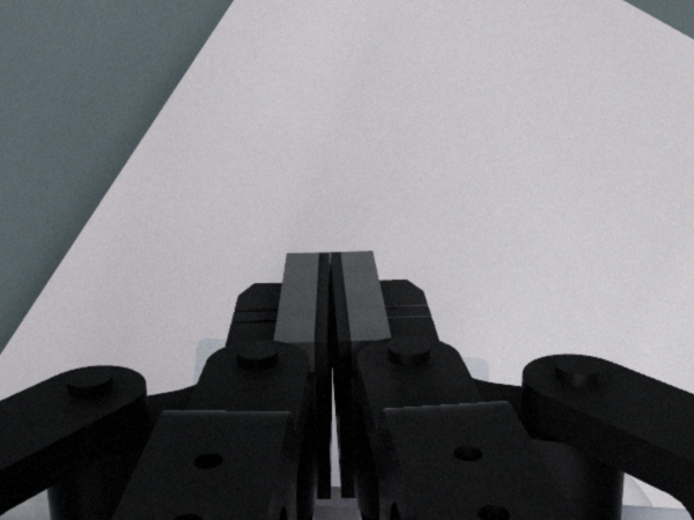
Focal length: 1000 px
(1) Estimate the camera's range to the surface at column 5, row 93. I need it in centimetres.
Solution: 142.5 centimetres
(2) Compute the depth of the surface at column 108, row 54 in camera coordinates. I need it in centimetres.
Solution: 143.7 centimetres
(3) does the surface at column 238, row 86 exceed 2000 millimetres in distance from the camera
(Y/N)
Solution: N
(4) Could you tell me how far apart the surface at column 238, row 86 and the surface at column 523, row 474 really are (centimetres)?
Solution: 59.5 centimetres
